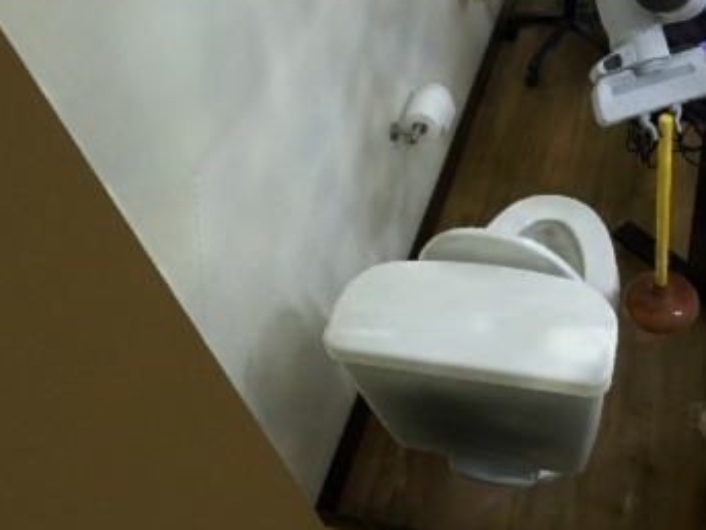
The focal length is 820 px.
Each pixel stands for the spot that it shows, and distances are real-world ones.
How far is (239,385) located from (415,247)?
0.997 m

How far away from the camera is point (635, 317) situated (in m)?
1.624

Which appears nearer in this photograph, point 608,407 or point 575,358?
point 575,358

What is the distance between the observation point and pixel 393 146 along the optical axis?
221.2cm

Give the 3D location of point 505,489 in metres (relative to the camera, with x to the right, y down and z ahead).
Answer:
(0.379, 0.552, 2.012)

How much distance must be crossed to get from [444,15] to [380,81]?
55.4 cm

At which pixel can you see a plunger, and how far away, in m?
[653, 303], 1.607 m

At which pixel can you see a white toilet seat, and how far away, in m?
[596,241], 1.870 m

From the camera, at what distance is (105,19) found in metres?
1.155

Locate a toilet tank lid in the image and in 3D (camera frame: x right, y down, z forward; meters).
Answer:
(534,327), at (0.295, 0.102, 1.308)

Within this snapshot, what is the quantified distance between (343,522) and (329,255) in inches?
25.32

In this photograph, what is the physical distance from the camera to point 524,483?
1.571m

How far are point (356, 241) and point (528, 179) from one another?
86.4cm

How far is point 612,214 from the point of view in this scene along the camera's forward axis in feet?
8.135

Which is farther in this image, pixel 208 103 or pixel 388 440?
pixel 388 440

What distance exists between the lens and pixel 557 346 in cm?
127.6

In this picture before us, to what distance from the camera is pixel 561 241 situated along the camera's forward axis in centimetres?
202.2

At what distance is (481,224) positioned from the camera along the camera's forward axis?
8.472 ft

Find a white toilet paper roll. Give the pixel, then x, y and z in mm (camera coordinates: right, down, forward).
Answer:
[427,101], at (204, -437, 2184)

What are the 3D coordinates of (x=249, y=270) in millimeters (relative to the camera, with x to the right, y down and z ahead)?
(-189, 9, 1587)

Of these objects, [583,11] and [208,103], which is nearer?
[208,103]
